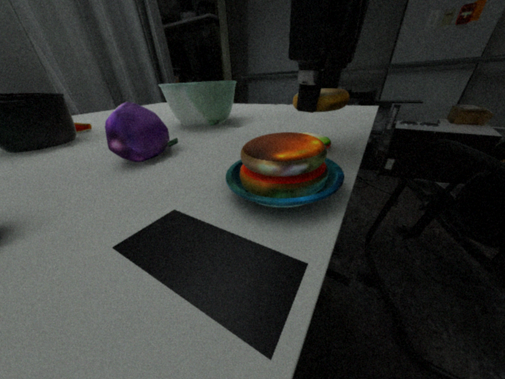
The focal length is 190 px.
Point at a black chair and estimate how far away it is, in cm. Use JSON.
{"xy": [504, 266], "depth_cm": 48.8}
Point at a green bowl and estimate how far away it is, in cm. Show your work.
Position in the image: (195, 109)
Edges: (169, 105), (233, 102)
Size in the image = sqrt((233 - 169)**2 + (105 - 102)**2) = 64 px
Real size ~ 13.2 cm
Distance = focal length * real size / size in the image = 190 * 13.2 / 64 = 39.2 cm
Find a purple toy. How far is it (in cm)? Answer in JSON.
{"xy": [130, 131], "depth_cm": 21.7}
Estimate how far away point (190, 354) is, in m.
0.070
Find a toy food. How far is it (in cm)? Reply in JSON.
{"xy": [277, 161], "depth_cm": 12.4}
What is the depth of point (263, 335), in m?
0.073
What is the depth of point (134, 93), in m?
1.096
